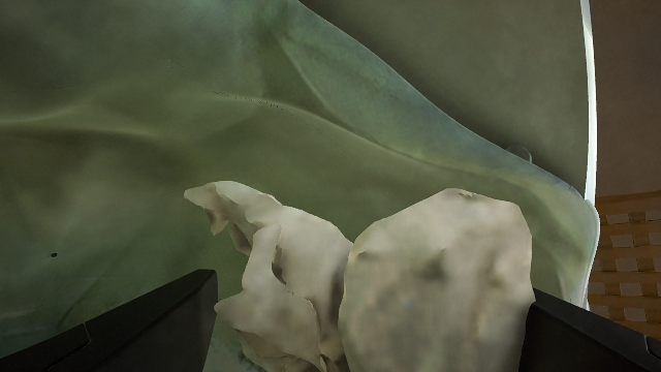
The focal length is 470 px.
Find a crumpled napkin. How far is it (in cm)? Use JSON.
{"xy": [469, 261], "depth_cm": 7.0}
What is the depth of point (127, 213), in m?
0.247
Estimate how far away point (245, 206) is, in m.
0.086
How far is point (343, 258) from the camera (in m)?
0.092
